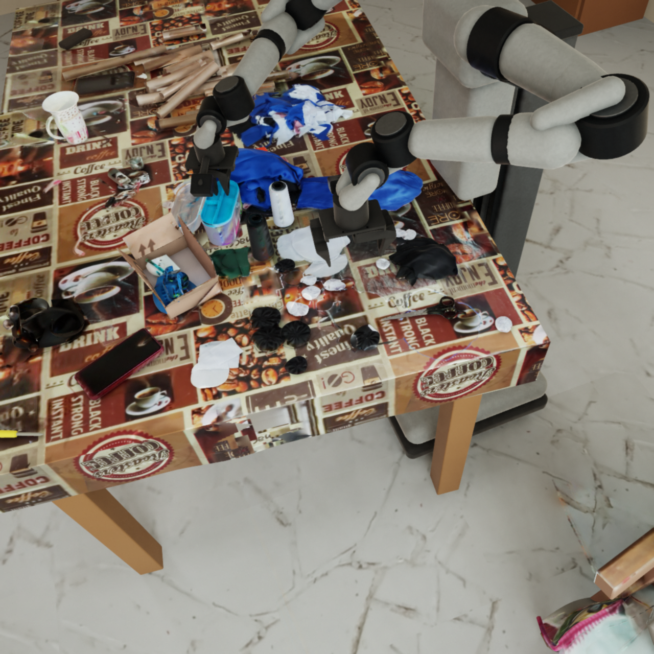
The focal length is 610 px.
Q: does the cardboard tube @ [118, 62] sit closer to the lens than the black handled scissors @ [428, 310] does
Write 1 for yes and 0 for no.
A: 0
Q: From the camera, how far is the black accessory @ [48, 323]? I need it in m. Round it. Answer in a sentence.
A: It's roughly 1.2 meters from the lens.
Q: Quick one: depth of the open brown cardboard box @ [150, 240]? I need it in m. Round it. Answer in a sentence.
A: Its depth is about 1.3 meters.
